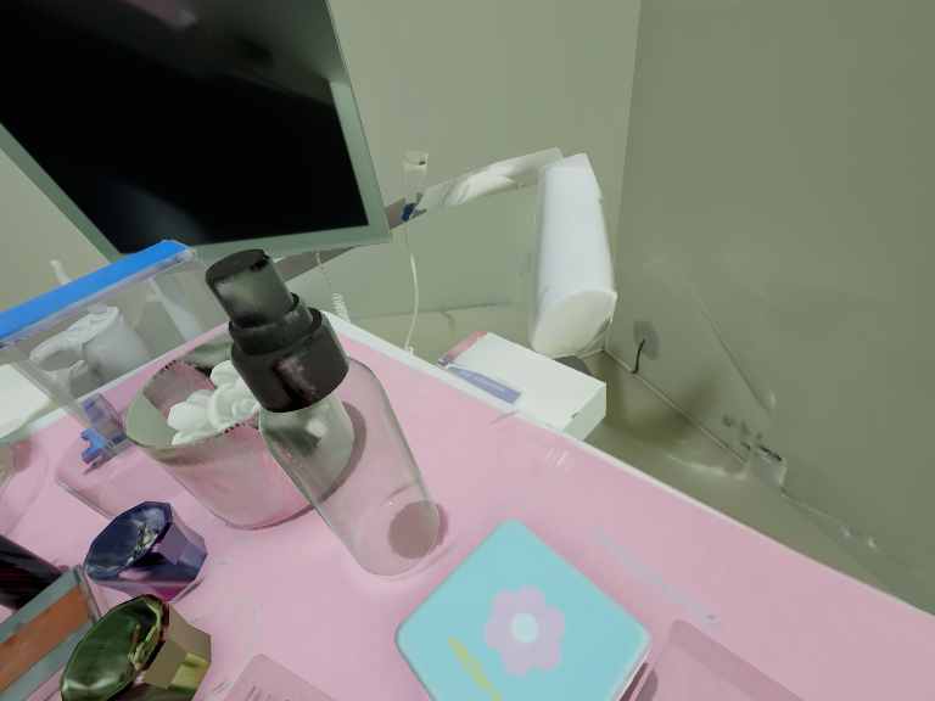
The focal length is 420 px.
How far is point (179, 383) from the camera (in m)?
0.196
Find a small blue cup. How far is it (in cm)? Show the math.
Location: (183, 550)
Edge pixels: (110, 522), (180, 592)
Apparent size = √((180 - 110)² + (592 - 522)²) = 99 px
Real size ≈ 3.9 cm
Distance from the camera = focal length · real size / apparent size = 420 · 3.9 / 99 = 16.5 cm
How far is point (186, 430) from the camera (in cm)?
17.5
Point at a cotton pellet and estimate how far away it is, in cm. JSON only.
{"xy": [224, 396], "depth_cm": 18.5}
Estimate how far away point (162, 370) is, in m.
0.188
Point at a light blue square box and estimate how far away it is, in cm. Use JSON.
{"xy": [556, 623], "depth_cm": 10.4}
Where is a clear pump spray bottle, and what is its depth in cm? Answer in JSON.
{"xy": [363, 437], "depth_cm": 11.3}
